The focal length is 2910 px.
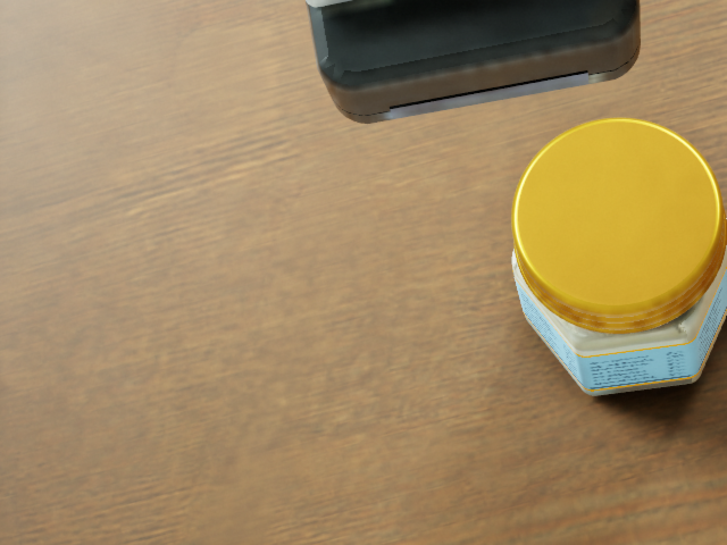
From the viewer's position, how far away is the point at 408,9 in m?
0.378

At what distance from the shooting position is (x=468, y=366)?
1.957 ft

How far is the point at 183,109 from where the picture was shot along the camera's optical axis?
626 millimetres

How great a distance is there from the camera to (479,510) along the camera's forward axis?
1.920 ft

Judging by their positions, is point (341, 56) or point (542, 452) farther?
point (542, 452)

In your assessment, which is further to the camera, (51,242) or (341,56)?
(51,242)

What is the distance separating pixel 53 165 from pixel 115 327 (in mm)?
41

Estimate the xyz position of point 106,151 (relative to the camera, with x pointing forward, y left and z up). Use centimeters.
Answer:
(62.5, 5.5, 2.6)

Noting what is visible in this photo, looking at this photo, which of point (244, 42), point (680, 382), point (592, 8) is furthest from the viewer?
point (244, 42)

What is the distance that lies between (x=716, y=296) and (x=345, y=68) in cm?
20.7

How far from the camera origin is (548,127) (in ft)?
2.011

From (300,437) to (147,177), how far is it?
69 millimetres

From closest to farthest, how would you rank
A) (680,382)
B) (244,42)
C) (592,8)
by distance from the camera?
1. (592,8)
2. (680,382)
3. (244,42)

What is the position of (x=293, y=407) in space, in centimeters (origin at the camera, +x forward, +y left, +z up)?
(59.9, 1.4, -2.8)

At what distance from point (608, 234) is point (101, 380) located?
120 mm

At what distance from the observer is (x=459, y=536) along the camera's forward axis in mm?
584

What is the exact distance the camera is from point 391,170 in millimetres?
614

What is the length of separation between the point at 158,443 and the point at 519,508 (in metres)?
0.076

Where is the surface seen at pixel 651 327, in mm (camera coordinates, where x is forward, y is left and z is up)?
(551, -55, -10)

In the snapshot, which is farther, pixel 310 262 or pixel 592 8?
pixel 310 262

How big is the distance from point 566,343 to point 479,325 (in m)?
0.035

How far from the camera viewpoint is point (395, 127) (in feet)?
2.027

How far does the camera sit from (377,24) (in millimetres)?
378
